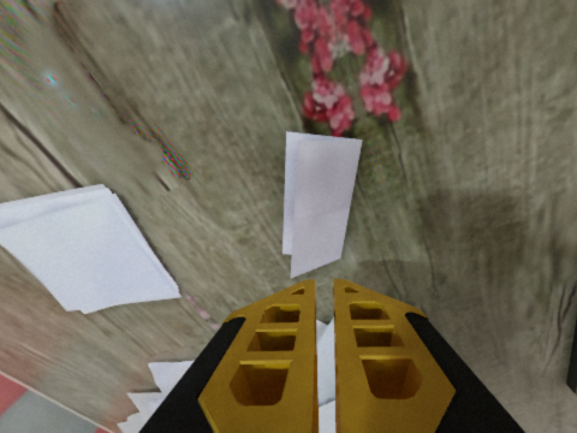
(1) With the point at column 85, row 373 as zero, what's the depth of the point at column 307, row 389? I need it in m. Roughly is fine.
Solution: -0.22 m
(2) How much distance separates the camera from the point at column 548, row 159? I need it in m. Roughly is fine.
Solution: 0.11 m
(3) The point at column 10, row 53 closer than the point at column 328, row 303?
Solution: yes
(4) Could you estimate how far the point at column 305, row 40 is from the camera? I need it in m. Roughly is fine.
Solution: 0.10 m
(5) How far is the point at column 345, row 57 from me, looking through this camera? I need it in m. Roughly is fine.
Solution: 0.10 m
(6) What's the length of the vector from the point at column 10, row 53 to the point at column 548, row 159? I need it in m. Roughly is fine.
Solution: 0.28 m
